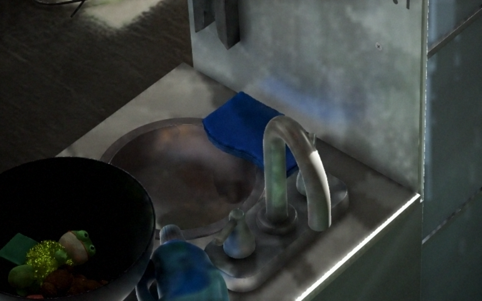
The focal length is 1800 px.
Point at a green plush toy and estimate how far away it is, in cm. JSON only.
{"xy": [72, 243], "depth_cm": 154.0}
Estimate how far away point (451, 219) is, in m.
1.76
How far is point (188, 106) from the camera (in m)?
1.77
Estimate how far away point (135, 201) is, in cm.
157.5
